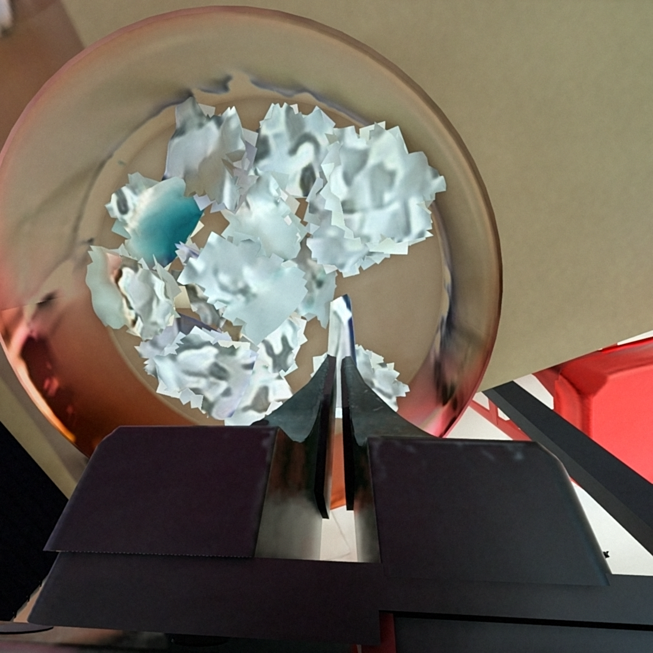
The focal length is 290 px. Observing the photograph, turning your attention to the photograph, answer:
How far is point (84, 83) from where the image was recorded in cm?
13.7

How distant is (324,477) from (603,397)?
2.267 feet

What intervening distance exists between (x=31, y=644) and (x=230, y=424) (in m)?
0.221

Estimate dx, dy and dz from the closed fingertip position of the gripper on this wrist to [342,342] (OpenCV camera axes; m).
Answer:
(0.006, -0.002, 0.072)

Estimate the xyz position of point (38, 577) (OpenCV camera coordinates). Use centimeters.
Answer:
(-24.8, 21.6, 25.2)

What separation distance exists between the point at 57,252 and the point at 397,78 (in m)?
0.222

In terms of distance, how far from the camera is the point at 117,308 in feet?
0.699

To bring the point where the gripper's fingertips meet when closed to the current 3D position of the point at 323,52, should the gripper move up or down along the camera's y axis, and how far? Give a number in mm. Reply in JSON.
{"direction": "up", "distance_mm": 143}

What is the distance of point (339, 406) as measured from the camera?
220mm

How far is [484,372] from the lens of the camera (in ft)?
0.560

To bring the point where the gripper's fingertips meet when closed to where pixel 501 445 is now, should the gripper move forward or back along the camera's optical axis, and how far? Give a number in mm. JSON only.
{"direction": "back", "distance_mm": 111}

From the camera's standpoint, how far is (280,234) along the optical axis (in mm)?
190

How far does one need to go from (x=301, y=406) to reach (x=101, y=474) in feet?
0.196

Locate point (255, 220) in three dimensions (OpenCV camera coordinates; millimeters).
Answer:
(-46, -69, 191)

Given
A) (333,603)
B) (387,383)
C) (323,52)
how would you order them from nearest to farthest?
(333,603)
(323,52)
(387,383)

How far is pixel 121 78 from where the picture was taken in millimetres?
145

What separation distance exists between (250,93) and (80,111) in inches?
3.77

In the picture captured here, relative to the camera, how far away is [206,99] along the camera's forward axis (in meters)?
0.189

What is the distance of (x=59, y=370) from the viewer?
191mm

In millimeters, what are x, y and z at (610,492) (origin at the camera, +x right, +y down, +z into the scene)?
(319, 186, 329)

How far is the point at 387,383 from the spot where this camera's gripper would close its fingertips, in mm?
113

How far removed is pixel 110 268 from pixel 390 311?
0.207m

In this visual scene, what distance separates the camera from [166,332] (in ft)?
0.736

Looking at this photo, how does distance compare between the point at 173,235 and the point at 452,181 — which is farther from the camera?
the point at 173,235

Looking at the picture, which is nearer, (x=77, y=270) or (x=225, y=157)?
(x=225, y=157)

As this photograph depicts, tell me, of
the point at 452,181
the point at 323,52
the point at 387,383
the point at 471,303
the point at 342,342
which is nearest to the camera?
the point at 323,52

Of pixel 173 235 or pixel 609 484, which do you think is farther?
pixel 609 484
